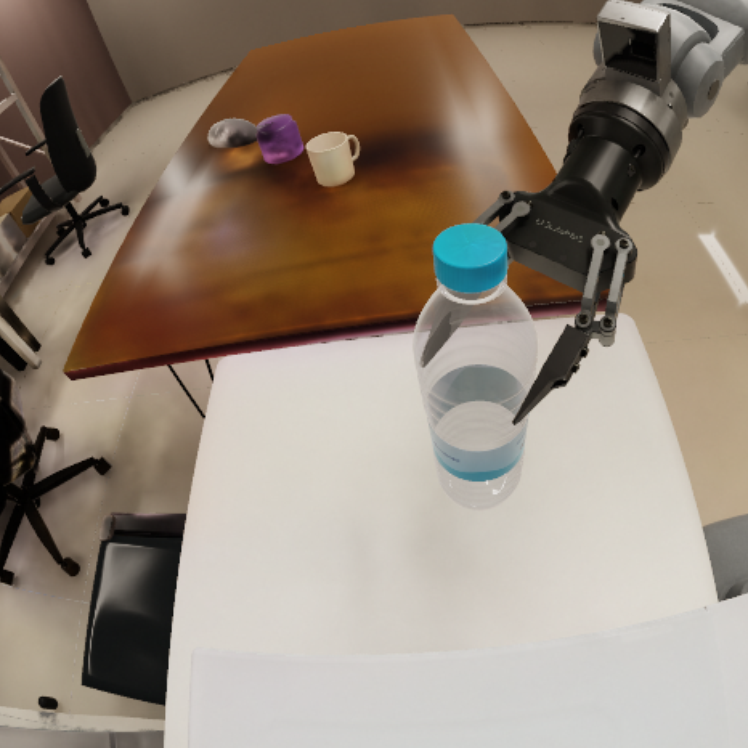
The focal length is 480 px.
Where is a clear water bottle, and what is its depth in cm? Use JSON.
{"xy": [464, 379], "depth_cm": 22.3}
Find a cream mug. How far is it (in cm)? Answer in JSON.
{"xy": [331, 154], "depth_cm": 89.4}
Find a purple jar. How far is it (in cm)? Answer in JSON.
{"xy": [273, 145], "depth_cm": 102.4}
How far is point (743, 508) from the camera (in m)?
1.090
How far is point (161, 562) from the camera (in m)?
0.729
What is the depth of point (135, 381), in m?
1.727
